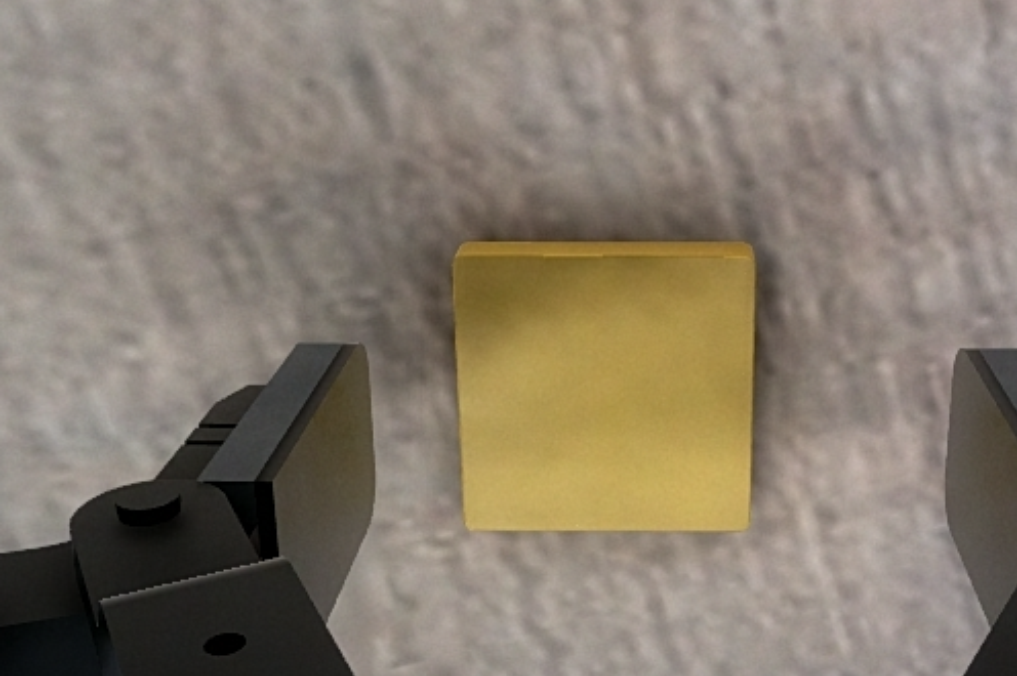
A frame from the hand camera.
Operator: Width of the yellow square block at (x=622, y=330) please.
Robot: The yellow square block at (x=622, y=330): about 3.6 centimeters.
